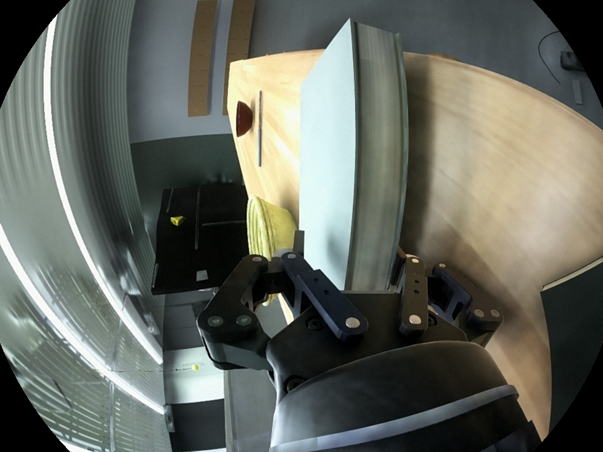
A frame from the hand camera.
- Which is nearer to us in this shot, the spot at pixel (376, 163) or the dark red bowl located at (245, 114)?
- the spot at pixel (376, 163)
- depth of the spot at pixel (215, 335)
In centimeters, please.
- 6.8 cm
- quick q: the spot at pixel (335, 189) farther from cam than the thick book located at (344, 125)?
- yes
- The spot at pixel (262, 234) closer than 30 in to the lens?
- yes
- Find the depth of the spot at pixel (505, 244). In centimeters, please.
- 8.2 cm
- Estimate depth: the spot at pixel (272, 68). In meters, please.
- 0.440 m
